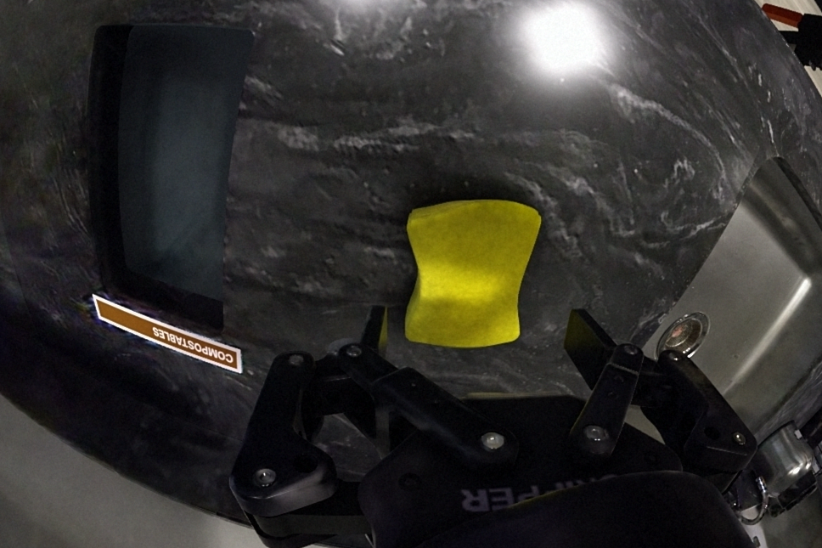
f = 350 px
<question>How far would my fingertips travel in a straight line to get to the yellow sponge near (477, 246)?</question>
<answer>0.044 m</answer>
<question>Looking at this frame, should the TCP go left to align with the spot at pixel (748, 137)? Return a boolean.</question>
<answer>False</answer>
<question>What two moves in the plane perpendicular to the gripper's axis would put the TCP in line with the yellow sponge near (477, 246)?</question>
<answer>Right 0.005 m / up 0.025 m</answer>
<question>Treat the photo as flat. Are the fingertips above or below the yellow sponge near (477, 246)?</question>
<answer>Below</answer>
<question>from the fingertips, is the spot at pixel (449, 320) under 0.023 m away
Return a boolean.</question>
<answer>False</answer>
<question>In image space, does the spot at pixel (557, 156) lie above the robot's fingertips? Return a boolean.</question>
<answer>True</answer>
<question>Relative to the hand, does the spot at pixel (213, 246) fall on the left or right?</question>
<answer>Left</answer>
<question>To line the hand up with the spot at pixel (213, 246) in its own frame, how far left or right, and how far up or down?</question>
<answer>Left 0.329 m / down 0.034 m</answer>
